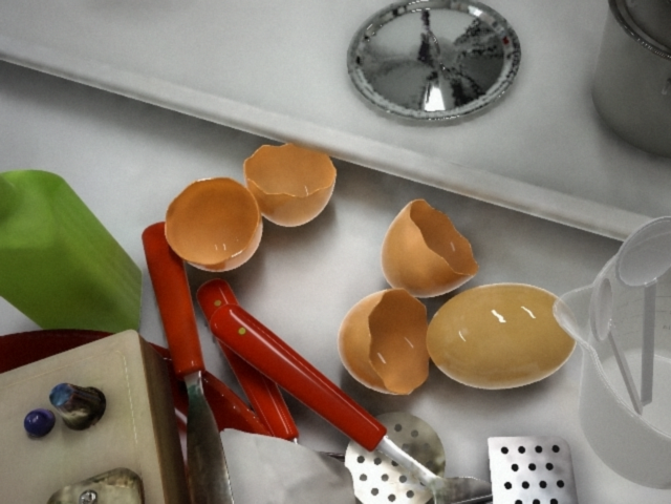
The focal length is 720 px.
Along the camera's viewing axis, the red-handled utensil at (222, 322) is 305 mm out.
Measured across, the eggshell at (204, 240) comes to 46 mm.
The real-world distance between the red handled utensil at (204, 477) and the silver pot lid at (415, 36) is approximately 272 mm.
